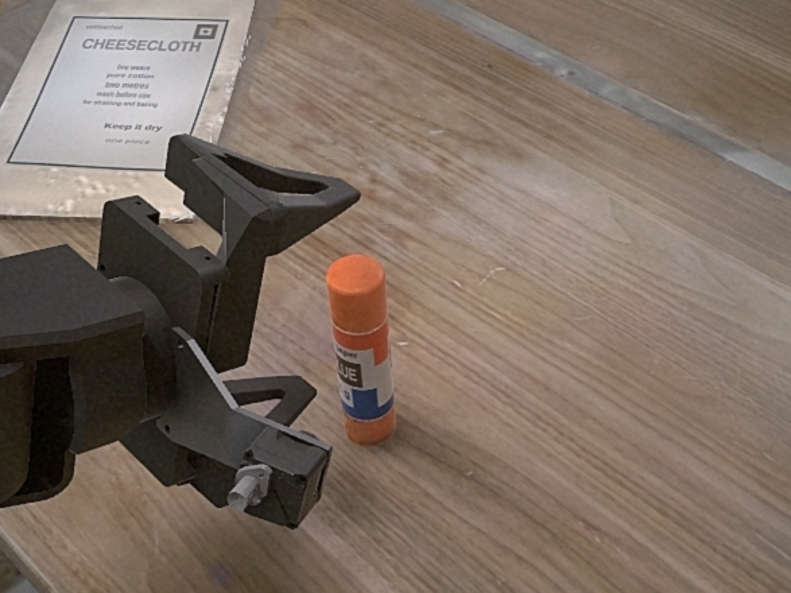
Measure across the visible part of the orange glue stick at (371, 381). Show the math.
Physical span ≈ 2.6 cm
Edges: (339, 385), (393, 379)
Apparent span = √((393 - 339)² + (385 - 379)²) = 54 px
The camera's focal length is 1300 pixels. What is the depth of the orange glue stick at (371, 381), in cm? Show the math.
Distance from the camera = focal length × physical span / apparent span = 1300 × 2.6 / 54 = 62.6 cm
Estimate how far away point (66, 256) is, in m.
0.49
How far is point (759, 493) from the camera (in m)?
0.61
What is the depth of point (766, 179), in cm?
75.7
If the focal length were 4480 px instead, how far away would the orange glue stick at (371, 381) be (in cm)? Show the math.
Distance from the camera = focal length × physical span / apparent span = 4480 × 2.6 / 54 = 215.7 cm
